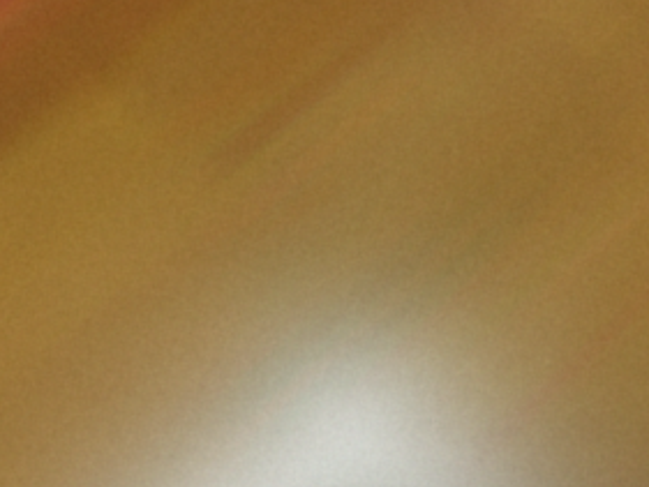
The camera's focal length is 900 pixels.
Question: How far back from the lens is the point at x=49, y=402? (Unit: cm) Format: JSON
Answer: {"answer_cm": 12.2}

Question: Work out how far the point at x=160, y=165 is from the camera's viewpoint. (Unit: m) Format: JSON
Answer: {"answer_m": 0.133}

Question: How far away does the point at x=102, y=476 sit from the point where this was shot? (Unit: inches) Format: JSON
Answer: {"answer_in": 4.6}

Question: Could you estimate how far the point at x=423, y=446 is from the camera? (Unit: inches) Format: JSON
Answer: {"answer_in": 4.5}

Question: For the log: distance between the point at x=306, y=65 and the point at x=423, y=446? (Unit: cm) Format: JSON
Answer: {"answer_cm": 5.9}

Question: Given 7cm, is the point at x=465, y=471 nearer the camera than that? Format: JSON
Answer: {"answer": false}

